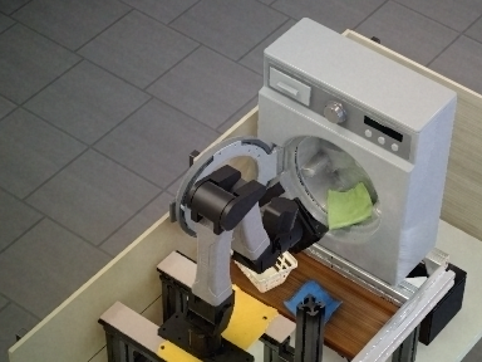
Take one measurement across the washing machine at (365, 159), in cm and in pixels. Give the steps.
True span ≈ 42.9 cm
Endpoints: (258, 106), (442, 198)
Apparent span = sqrt((442 - 258)^2 + (198 - 106)^2) = 206 px
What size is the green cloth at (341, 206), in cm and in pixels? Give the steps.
True span ≈ 9.7 cm
Endpoints: (326, 210), (370, 199)
Apparent span = sqrt((370 - 326)^2 + (210 - 199)^2) = 45 px
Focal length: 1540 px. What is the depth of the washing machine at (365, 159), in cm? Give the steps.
Distance = focal length * true span / apparent span = 1540 * 42.9 / 206 = 320.7 cm
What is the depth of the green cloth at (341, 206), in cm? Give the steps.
Distance = focal length * true span / apparent span = 1540 * 9.7 / 45 = 332.0 cm
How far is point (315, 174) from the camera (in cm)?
335.7
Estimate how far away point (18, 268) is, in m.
4.491
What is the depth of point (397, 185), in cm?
308.1
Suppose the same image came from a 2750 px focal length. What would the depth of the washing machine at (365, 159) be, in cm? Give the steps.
Distance = focal length * true span / apparent span = 2750 * 42.9 / 206 = 572.7 cm
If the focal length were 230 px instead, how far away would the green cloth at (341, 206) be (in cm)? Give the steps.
Distance = focal length * true span / apparent span = 230 * 9.7 / 45 = 49.6 cm
